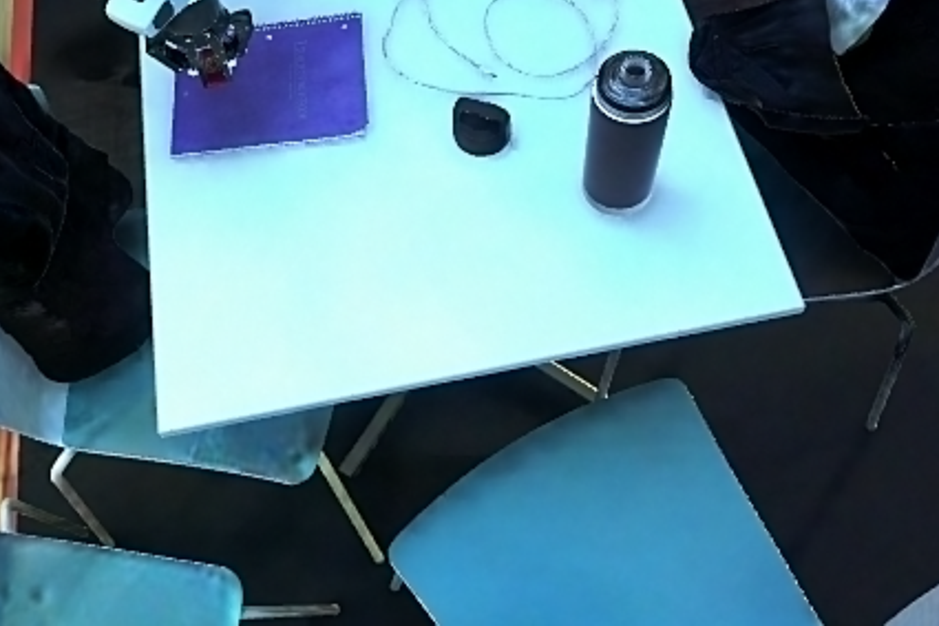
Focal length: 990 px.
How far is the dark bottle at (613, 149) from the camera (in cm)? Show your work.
Actual span ~ 8.4 cm
Endpoints: (585, 145), (660, 156)
Apparent span = sqrt((660 - 585)**2 + (156 - 145)**2) = 76 px
Distance from the camera = focal length * actual span / apparent span = 990 * 8.4 / 76 = 109.4 cm
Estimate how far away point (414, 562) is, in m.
1.291
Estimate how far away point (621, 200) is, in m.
1.177
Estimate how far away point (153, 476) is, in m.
1.894
